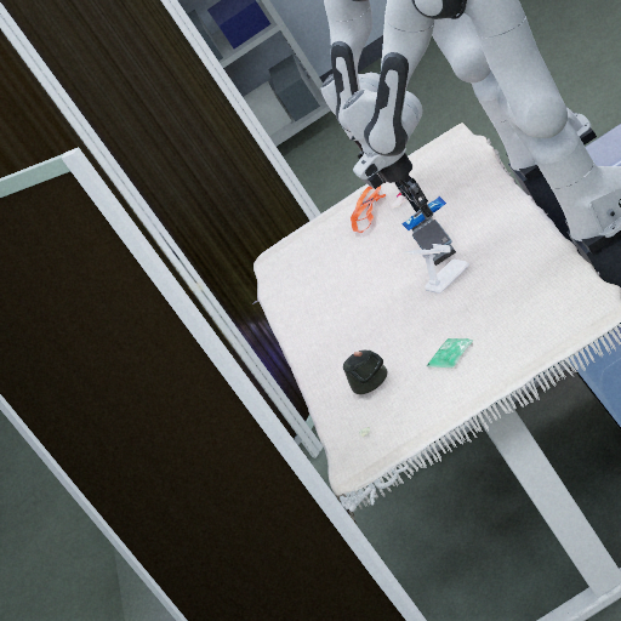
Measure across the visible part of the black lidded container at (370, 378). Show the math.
Actual size ≈ 6.4 cm
Endpoints: (360, 366), (377, 387)
Size in pixels = √((377 − 360)² + (387 − 366)²) = 27 px
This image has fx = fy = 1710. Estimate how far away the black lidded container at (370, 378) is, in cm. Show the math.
Depth = focal length × actual size / size in pixels = 1710 × 6.4 / 27 = 405.3 cm
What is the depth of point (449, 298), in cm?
400.9
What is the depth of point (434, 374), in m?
3.77
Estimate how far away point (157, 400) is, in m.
3.25
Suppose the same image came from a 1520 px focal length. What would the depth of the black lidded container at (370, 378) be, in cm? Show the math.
Depth = focal length × actual size / size in pixels = 1520 × 6.4 / 27 = 360.3 cm
